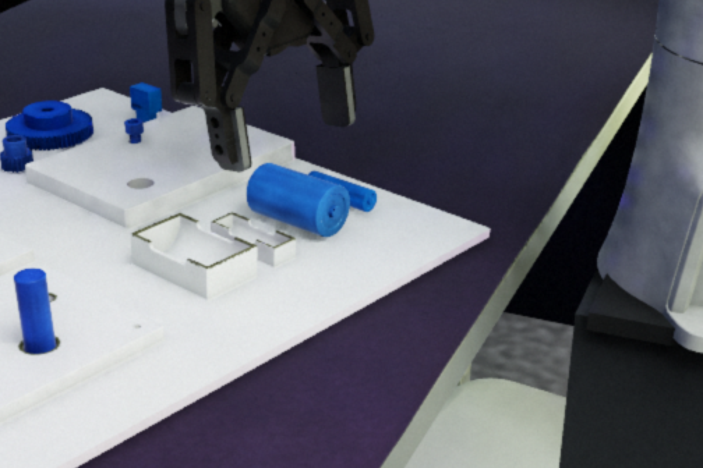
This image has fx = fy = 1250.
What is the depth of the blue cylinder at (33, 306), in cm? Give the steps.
Real size ≈ 4.4 cm
Endpoints: (28, 268), (40, 353)
Size in the image = √((40 − 28)² + (353 − 268)²) = 86 px
Depth = focal length × real size / size in the image = 1250 × 4.4 / 86 = 64.0 cm
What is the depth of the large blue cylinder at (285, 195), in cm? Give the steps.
Real size ≈ 6.5 cm
Endpoints: (248, 183), (347, 216)
Size in the image = √((347 − 248)² + (216 − 183)²) = 104 px
Depth = focal length × real size / size in the image = 1250 × 6.5 / 104 = 78.1 cm
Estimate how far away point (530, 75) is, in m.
1.051
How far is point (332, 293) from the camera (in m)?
0.708
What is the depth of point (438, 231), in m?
0.777
